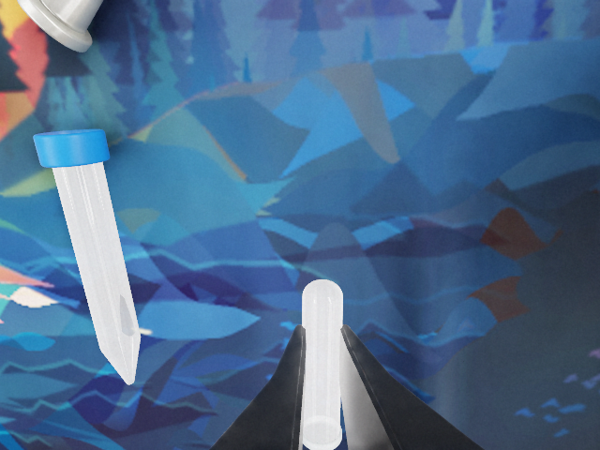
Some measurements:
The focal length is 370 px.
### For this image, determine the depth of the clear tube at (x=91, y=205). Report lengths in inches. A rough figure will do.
around 5 inches

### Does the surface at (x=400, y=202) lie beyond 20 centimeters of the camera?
no

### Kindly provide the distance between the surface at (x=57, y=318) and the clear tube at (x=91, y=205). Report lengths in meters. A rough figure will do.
around 0.07 meters

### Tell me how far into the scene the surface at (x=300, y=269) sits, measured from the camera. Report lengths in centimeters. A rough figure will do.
around 16 centimeters

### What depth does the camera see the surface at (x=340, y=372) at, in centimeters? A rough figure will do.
around 11 centimeters

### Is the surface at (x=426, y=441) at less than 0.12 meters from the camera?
yes

